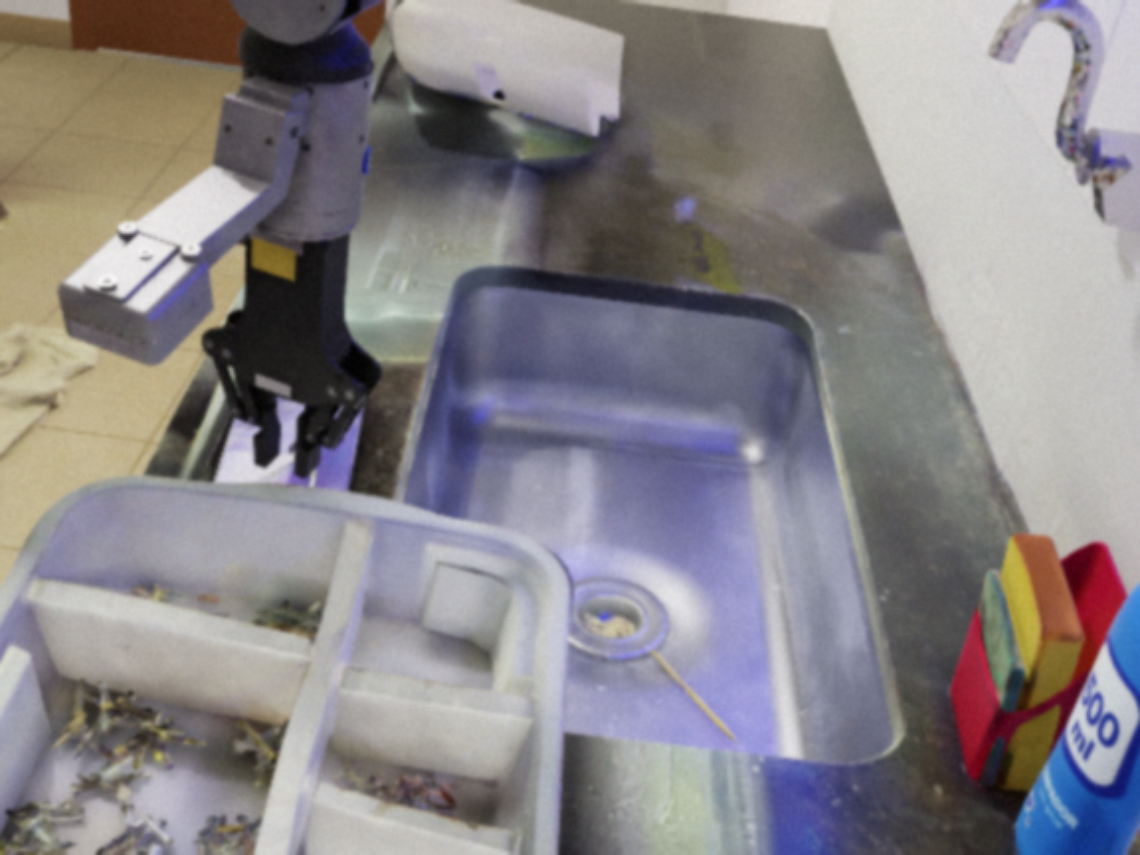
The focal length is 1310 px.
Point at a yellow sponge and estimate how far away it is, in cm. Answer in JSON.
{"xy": [1040, 650], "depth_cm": 62.9}
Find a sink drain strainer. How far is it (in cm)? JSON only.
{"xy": [636, 614], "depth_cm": 99.4}
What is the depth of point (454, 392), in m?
1.135
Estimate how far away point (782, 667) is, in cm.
94.4
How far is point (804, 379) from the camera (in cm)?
111.0
